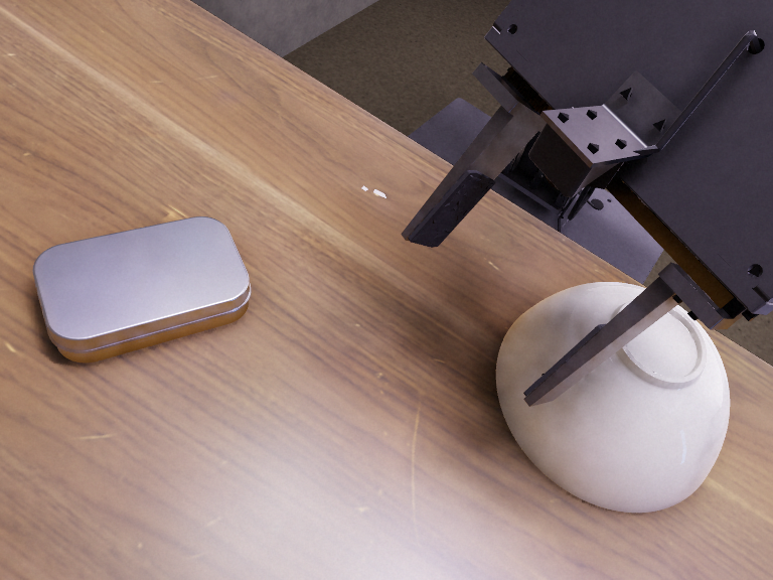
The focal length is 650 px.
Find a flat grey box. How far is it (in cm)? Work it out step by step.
Location: (175, 276)
Edges: (128, 230), (158, 344)
Size in the image = √((158 - 128)² + (344 - 230)²) = 118 px
True size ≈ 6.3 cm
Distance = focal length · true size / size in the image = 650 · 6.3 / 118 = 34.7 cm
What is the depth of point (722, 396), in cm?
34.6
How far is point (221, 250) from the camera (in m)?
0.351
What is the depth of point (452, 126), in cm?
134.6
